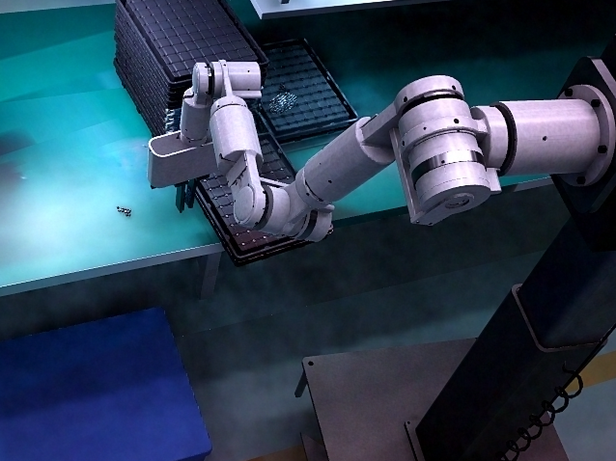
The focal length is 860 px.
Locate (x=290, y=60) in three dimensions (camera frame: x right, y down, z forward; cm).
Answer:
(-4.2, -40.0, 202.5)

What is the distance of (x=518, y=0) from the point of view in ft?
7.990

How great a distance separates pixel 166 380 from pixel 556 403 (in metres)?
1.114

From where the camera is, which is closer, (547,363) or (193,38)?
(547,363)

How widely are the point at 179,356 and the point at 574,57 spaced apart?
1309mm

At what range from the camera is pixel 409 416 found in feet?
6.581

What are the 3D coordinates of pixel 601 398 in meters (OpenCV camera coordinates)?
(0.846, 0.487, 2.509)

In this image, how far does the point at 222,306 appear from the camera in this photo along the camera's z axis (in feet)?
8.003

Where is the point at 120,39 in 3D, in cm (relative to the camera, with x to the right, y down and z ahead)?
(-39.8, -40.6, 181.9)

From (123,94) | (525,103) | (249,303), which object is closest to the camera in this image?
(525,103)

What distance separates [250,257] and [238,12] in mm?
785

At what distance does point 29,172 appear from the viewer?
1706 millimetres

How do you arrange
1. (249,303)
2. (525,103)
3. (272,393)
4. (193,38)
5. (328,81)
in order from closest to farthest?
(525,103), (193,38), (328,81), (272,393), (249,303)

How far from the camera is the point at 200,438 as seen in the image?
2.071 meters

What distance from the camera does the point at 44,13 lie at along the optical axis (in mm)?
2007

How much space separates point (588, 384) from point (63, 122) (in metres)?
1.662

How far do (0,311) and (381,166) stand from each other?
1.500m

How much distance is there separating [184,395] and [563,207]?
1527mm

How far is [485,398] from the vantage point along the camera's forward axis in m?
1.652

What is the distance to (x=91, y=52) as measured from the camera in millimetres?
1956

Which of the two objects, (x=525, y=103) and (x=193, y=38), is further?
(x=193, y=38)

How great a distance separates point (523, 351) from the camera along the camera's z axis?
1.510 meters

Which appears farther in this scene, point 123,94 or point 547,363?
point 123,94
